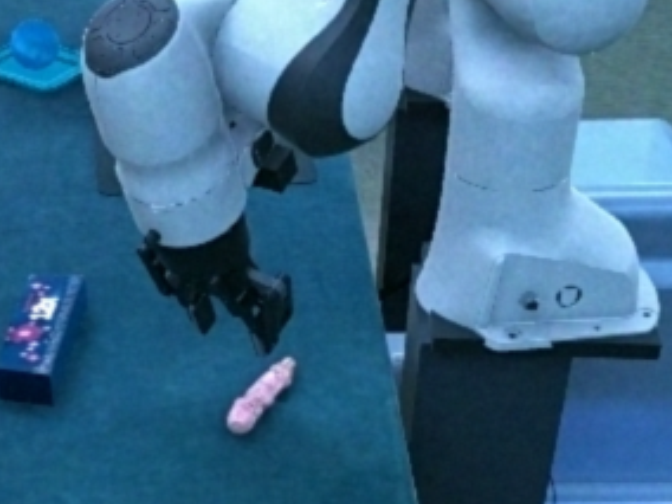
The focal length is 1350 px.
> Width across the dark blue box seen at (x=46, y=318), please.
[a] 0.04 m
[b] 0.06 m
b
